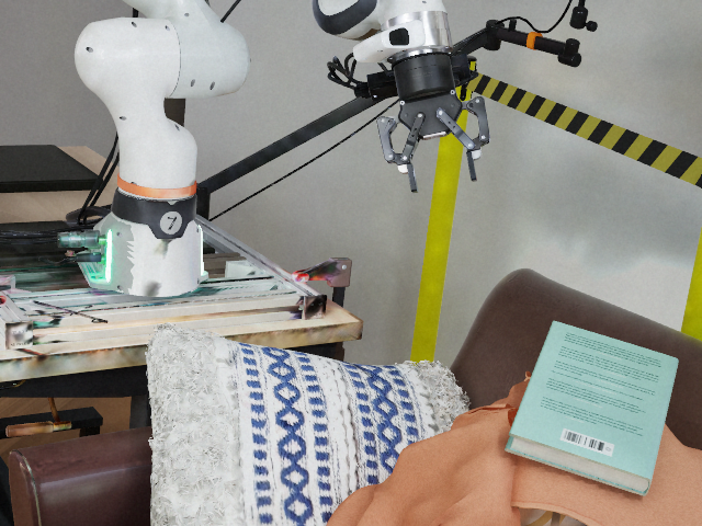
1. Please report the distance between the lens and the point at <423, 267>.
3.28 m
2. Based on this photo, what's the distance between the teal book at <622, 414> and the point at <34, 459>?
0.72 m
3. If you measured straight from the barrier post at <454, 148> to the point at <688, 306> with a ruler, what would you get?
1.16 m
